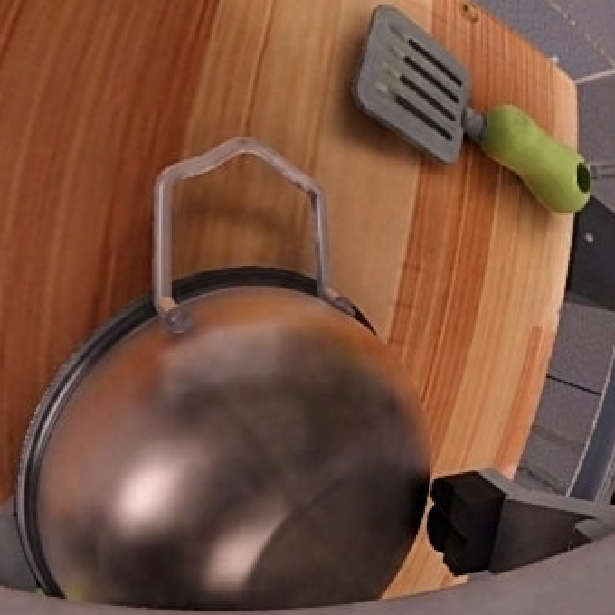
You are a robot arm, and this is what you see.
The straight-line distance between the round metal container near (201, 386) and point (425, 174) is 85 mm.
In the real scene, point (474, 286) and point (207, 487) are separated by 99 mm, point to point.
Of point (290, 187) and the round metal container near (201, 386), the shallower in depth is the round metal container near (201, 386).
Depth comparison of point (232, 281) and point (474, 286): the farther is point (474, 286).
